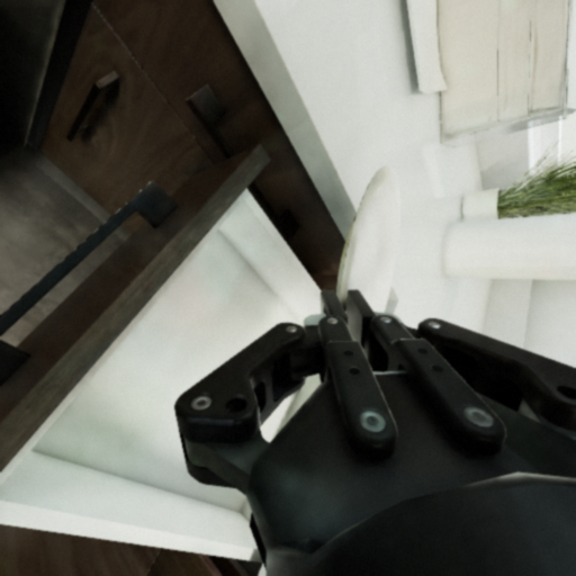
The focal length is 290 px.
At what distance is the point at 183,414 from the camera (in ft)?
0.251

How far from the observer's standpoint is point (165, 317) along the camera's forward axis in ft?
1.119

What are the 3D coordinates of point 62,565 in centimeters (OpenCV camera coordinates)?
(-37.3, 45.8, 47.1)

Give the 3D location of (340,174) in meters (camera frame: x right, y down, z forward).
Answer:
(0.059, -0.127, 0.320)

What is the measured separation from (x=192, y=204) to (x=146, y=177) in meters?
0.364

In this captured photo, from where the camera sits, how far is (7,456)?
16.9 centimetres

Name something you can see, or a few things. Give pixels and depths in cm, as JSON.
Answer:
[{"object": "small white plate", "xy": [366, 254], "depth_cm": 22.9}, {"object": "white paper towel roll", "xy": [532, 250], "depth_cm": 49.0}]

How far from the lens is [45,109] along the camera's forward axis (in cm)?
54.0

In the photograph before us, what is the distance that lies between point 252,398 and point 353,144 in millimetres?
337

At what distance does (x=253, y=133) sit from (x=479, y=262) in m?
0.476

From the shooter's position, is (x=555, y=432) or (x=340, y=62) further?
(x=340, y=62)

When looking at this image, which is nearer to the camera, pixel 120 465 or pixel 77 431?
pixel 77 431

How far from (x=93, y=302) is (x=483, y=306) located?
1.040 m

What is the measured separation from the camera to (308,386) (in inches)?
20.38

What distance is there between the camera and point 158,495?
0.327 metres

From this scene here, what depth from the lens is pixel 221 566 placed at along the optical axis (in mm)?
363

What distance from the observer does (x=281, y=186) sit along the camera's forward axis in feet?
1.307

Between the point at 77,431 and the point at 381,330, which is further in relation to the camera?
the point at 77,431
